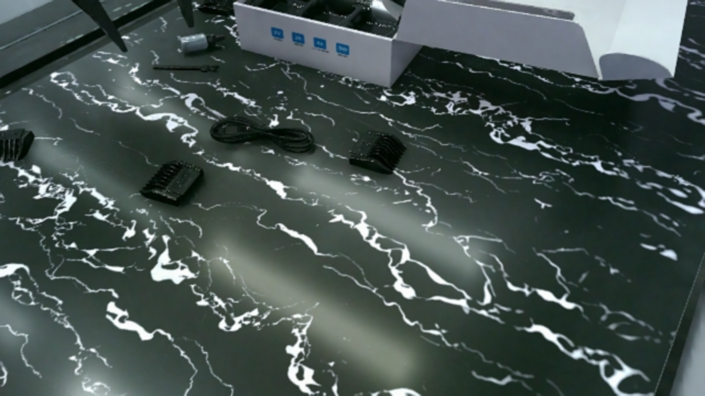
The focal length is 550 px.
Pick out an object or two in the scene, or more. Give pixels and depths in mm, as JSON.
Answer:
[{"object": "black guide comb", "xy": [17, 138], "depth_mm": 572}, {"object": "small black cleaning brush", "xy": [206, 67], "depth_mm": 671}]

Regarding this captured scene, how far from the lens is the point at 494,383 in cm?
38.8

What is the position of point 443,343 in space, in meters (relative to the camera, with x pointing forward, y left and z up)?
(0.411, -0.068, -0.108)

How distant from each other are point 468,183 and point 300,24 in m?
0.273

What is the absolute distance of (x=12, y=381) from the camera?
397 mm

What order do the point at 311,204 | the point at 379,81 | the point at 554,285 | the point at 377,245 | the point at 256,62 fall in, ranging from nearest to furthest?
the point at 554,285 → the point at 377,245 → the point at 311,204 → the point at 379,81 → the point at 256,62

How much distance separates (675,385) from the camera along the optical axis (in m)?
0.426

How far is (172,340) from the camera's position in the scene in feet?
1.368

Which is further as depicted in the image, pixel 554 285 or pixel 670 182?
pixel 670 182

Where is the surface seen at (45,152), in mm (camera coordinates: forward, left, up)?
(572, 318, 47)

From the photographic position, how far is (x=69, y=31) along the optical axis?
29.28 inches

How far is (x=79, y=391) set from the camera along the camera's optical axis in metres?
0.390

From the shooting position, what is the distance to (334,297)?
441 mm

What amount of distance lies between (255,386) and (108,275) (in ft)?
0.546

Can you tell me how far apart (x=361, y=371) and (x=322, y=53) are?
390mm

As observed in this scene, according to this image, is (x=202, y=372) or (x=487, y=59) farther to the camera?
(x=487, y=59)

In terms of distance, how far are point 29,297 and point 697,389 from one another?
1.631 ft

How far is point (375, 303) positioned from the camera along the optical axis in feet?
1.432
